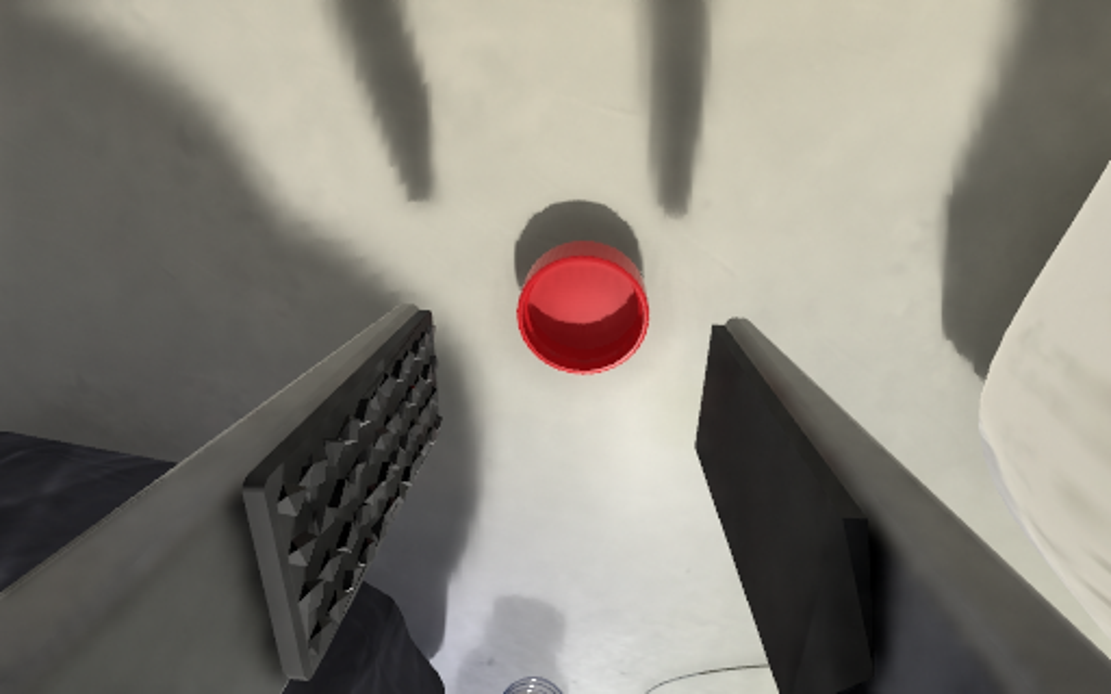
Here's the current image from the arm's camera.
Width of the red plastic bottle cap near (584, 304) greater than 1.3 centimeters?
Yes
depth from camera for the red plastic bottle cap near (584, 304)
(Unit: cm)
About 12.7 centimeters
